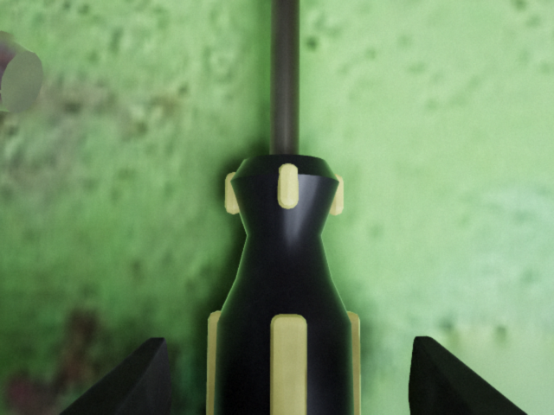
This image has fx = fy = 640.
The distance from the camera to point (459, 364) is 0.097 m.
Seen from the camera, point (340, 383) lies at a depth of 0.109 m.
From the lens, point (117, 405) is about 0.083 m away.
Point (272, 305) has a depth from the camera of 0.108 m.
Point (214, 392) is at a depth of 0.113 m.
